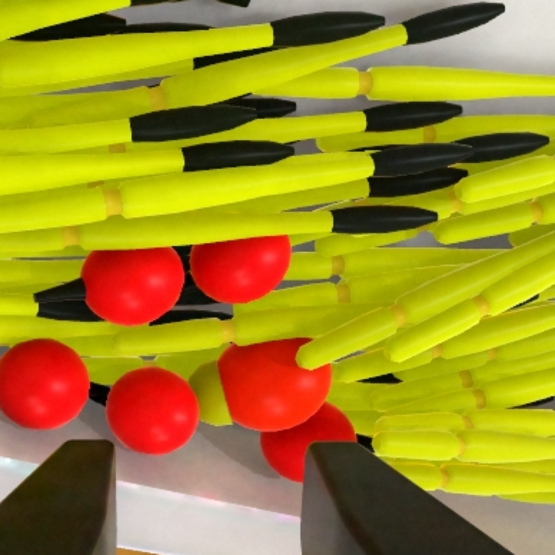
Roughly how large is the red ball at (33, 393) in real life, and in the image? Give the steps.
Actual size ≈ 1.1 cm
Edges: (8, 417), (78, 353)
Size in pixels = sqrt((78 - 8)^2 + (417 - 353)^2) = 95 px
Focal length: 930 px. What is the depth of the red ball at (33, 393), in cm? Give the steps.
Depth = focal length * actual size / size in pixels = 930 * 1.1 / 95 = 10.8 cm
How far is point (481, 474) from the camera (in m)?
0.14
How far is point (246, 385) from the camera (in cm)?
11.7
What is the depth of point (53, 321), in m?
0.12
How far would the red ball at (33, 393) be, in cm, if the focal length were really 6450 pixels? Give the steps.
Depth = focal length * actual size / size in pixels = 6450 * 1.1 / 95 = 74.7 cm
